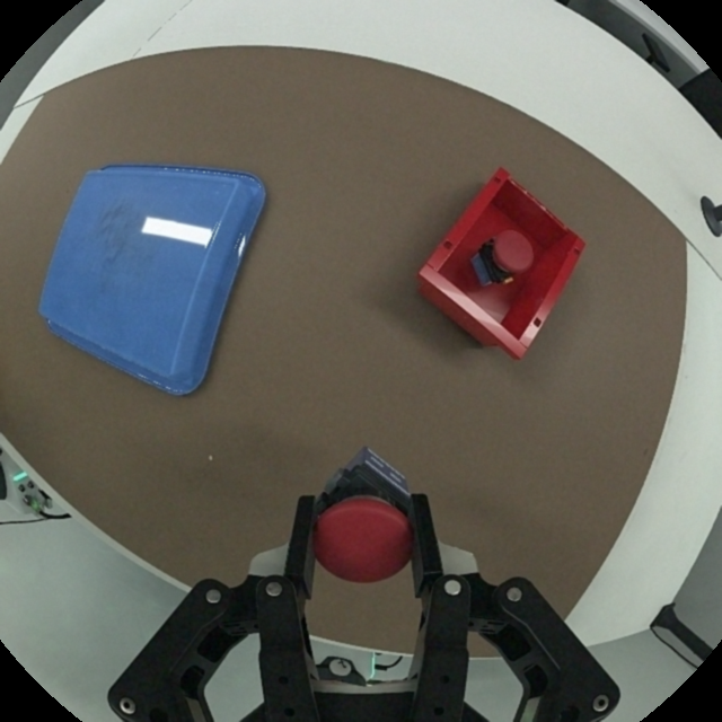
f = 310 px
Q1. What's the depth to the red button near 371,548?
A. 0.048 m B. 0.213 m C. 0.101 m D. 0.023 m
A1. C

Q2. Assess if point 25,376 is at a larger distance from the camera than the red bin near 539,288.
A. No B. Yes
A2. B

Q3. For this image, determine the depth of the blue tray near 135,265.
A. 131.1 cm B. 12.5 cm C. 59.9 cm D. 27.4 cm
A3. D

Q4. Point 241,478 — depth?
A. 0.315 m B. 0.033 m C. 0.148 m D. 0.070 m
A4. A

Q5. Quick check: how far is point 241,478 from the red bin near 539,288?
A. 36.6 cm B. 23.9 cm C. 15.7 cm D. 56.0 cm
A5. A

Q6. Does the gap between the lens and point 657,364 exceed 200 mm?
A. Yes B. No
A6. A

